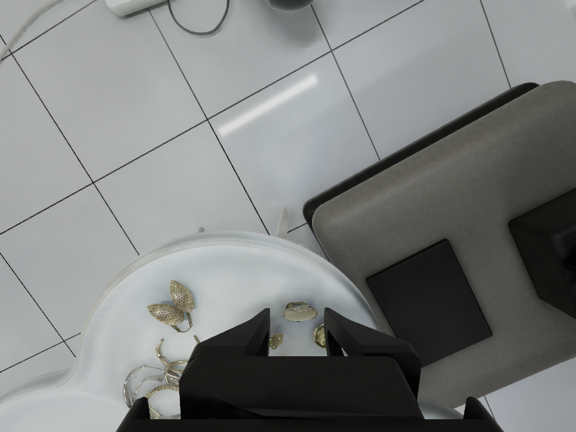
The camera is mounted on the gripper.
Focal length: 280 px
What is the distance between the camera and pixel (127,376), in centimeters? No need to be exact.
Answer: 20
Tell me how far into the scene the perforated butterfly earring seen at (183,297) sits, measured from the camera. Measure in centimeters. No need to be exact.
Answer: 18
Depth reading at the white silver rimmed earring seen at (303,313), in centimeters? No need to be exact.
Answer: 18
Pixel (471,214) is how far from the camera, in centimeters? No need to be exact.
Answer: 45
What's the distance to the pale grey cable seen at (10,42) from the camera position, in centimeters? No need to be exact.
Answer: 58
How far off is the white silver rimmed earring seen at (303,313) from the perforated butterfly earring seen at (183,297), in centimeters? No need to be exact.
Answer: 8
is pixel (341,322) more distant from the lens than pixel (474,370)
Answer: No
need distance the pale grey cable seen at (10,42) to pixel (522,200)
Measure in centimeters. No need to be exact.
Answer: 101
